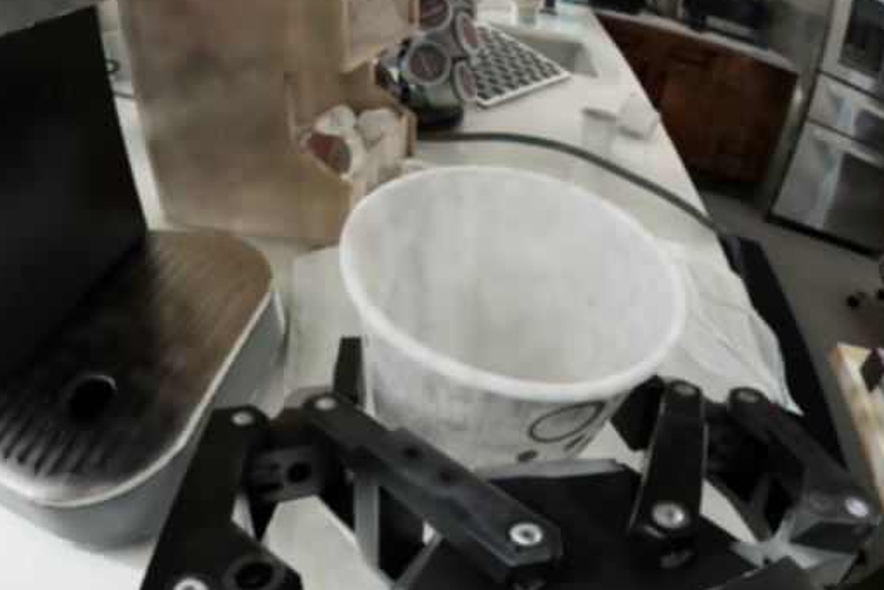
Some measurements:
TCP correction for the white patterned paper cup at x=481, y=359	0.8 cm to the right, 1.4 cm down
the point at x=26, y=139 L-R distance from jaws	21.0 cm to the left
required lateral move for the drip plate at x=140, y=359	Left
finger-to-clear plastic bag at x=720, y=322 gap	10.7 cm
tool tip to the drip plate along axis	5.9 cm
in-plane offset from the gripper's centerline to the point at x=286, y=367	8.2 cm to the left, 5.4 cm down
